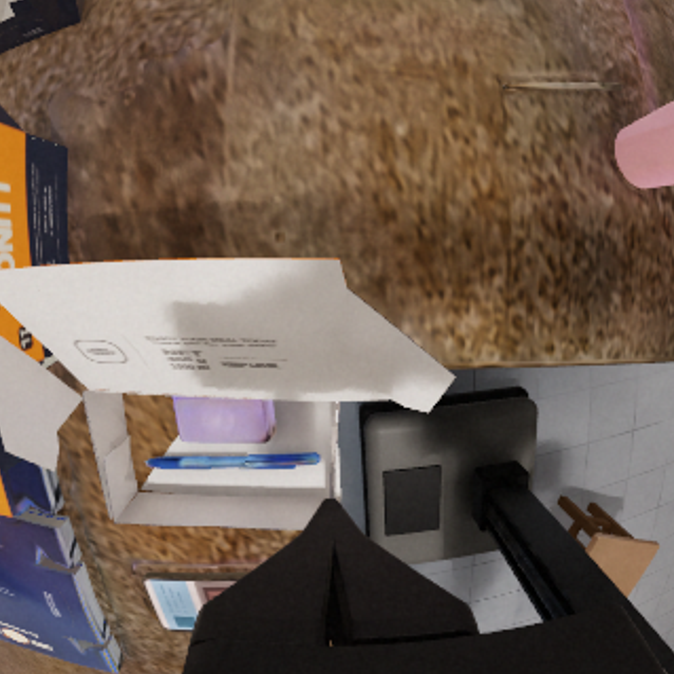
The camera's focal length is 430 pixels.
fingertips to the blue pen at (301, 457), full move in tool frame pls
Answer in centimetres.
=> Left 2.1 centimeters, then down 8.8 centimeters, then forward 18.4 centimeters.
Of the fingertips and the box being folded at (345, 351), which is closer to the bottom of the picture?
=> The fingertips.
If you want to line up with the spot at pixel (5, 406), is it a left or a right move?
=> Left.
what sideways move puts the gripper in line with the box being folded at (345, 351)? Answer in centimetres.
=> Right 0.8 centimeters.
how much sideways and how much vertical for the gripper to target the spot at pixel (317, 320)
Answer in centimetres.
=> Left 0.5 centimeters, then up 4.6 centimeters.
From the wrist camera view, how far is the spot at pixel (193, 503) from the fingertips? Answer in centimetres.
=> 24.1 centimeters.
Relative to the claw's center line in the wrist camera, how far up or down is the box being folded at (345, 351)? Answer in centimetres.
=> Up 2.6 centimeters.
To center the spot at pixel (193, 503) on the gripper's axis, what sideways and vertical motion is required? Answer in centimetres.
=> Left 11.1 centimeters, then down 13.0 centimeters.
